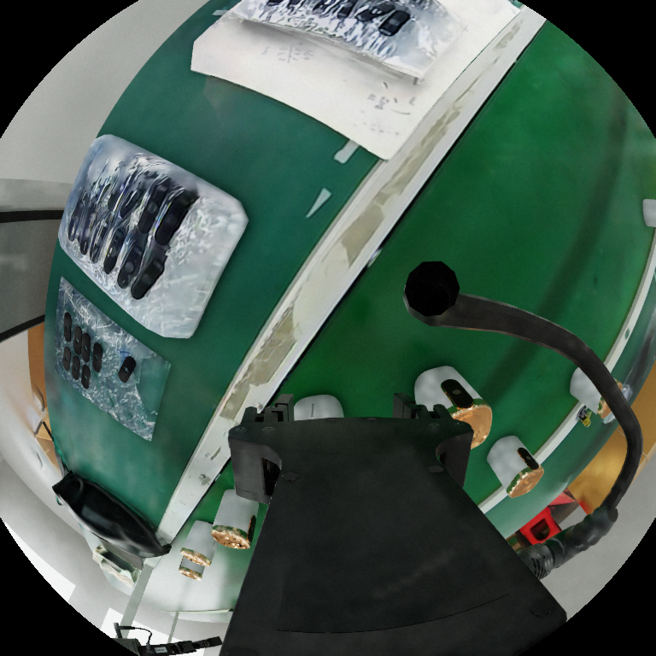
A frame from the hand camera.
Input: What's the camera's distance to the black bag seen at x=114, y=526?
Output: 294 mm
Input: What's the camera's distance to the clear plastic sheet seen at x=125, y=404?
Output: 244 mm
Input: What distance is point x=370, y=505 from the camera at?
Output: 44 mm
Input: How do point x=61, y=347 and the white canister seen at x=197, y=546 compare, which is closer to the camera?
Output: Point x=61, y=347
Input: What distance is point x=432, y=351 from the camera at?
Output: 238 mm
